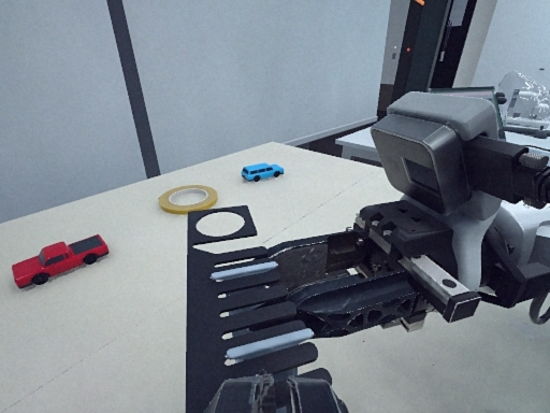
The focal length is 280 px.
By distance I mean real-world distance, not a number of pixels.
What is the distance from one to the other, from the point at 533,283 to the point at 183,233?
0.441 metres

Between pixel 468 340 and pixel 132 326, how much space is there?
14.50 inches

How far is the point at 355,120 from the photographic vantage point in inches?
65.45

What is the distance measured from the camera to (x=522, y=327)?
0.312 meters

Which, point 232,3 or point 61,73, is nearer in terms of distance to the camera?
point 61,73

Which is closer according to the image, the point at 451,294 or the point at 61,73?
the point at 451,294

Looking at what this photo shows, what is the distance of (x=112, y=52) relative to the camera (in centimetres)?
64.6

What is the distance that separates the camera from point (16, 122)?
556mm

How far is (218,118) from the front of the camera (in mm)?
970

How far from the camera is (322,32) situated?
47.52 inches

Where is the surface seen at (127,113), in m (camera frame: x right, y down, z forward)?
(-0.380, -0.239, 0.712)

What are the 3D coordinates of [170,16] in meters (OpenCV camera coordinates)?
(-0.285, -0.515, 0.753)

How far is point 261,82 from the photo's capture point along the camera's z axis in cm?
105.4

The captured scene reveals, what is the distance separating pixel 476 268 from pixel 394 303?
45 mm

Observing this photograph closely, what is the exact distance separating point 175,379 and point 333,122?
1.445 m

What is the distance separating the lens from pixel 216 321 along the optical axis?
4.26 inches

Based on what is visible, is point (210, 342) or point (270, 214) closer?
point (210, 342)

